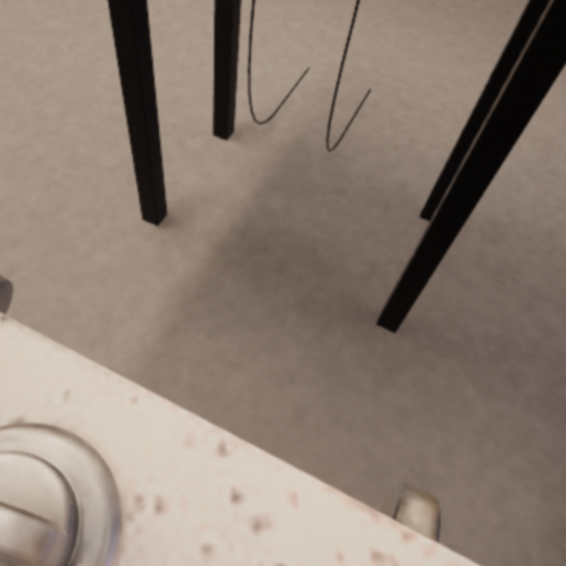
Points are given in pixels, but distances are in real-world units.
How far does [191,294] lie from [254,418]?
0.769 feet

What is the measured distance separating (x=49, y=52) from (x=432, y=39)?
983 mm

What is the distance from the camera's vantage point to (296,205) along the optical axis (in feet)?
3.301

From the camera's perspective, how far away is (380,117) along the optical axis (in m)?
1.185

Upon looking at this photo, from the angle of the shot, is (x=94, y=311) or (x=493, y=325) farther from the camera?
(x=493, y=325)

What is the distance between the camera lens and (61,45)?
1202 mm

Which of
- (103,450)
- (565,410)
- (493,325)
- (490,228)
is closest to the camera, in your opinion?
(103,450)

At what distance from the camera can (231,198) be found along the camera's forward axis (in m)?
0.998

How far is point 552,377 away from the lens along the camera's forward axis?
0.869 m

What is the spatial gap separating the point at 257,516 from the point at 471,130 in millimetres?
828

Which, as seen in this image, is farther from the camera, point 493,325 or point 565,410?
point 493,325

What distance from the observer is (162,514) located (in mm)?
132

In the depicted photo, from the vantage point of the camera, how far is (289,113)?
1.156 metres

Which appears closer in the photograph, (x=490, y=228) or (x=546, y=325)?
(x=546, y=325)

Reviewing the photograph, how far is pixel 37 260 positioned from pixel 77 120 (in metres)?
0.369

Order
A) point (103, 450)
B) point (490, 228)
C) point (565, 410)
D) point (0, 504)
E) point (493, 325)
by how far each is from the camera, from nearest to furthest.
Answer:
point (0, 504) < point (103, 450) < point (565, 410) < point (493, 325) < point (490, 228)

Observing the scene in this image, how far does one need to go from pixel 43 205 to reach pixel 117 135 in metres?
0.228

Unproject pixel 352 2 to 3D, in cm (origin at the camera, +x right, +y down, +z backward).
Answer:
(19.5, -80.2, -145.5)

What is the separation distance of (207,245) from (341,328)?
0.920 ft

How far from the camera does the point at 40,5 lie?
128.4 cm

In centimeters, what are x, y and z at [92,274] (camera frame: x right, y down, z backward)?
(-32.6, -1.7, -86.6)

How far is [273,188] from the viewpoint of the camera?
40.30 inches

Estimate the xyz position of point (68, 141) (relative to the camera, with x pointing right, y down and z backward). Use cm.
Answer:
(-44.3, -29.4, -103.0)
